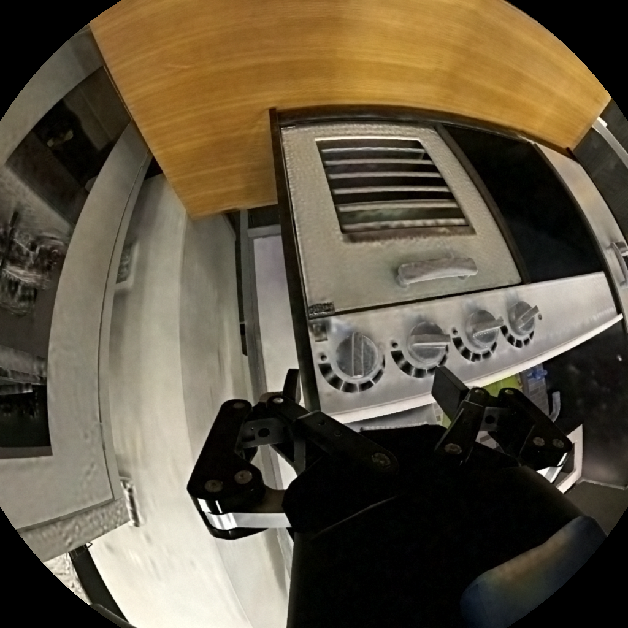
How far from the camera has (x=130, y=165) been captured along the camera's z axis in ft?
1.435

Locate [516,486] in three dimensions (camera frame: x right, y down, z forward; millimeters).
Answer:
(34, 29, 26)

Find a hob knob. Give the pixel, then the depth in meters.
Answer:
[434, 341], 0.214 meters

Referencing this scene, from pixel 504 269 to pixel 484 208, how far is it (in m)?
0.102

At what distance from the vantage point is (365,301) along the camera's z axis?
0.253 metres

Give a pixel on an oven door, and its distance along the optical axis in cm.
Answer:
[381, 211], 29.5 cm

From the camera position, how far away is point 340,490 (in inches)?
2.39

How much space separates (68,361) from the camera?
26.1cm

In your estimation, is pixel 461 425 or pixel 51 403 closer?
pixel 461 425

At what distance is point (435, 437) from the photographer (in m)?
0.081

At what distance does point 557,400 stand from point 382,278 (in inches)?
19.58

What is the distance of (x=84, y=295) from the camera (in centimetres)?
31.6

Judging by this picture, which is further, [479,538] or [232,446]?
[232,446]

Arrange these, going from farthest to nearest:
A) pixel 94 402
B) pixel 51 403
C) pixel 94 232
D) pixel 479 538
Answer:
pixel 94 232 > pixel 94 402 > pixel 51 403 > pixel 479 538

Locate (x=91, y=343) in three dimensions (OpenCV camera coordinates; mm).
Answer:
(-391, 51, 323)

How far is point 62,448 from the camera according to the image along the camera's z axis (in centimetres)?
20.0

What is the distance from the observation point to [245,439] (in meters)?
0.104

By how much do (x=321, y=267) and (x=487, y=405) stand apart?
20.5 centimetres
